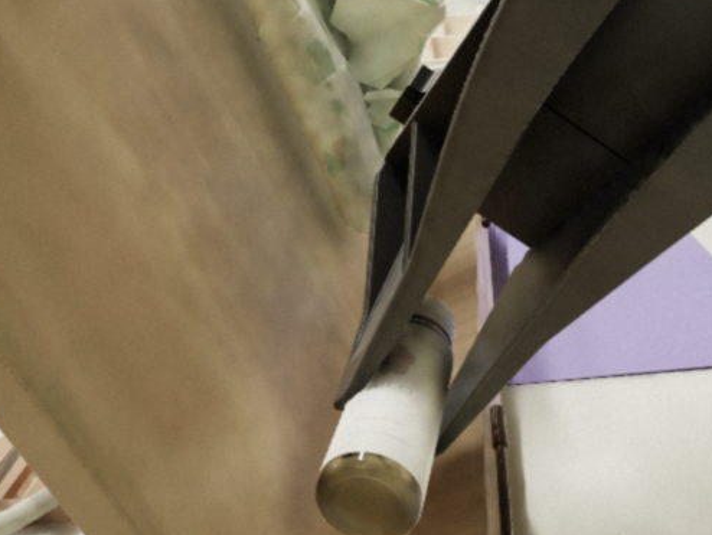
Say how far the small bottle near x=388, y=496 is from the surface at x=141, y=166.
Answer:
0.092 m
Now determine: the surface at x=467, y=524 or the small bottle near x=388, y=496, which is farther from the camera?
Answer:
the surface at x=467, y=524
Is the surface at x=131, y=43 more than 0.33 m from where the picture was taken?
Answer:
no
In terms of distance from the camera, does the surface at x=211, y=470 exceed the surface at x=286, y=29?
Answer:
no
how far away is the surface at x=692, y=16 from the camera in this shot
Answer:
0.172 m
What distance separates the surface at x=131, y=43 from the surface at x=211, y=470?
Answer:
0.108 m
